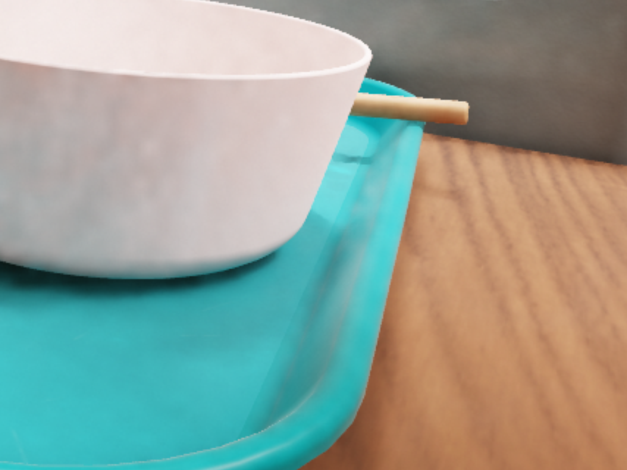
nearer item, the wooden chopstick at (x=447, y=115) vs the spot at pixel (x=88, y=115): spot at pixel (x=88, y=115)
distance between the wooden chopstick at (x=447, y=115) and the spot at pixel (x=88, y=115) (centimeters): 16
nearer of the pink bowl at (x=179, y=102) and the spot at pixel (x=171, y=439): spot at pixel (x=171, y=439)
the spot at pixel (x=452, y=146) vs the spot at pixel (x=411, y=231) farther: spot at pixel (x=452, y=146)
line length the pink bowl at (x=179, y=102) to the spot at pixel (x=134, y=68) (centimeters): 11
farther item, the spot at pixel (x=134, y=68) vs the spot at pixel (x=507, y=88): spot at pixel (x=507, y=88)
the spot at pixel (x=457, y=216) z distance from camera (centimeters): 30
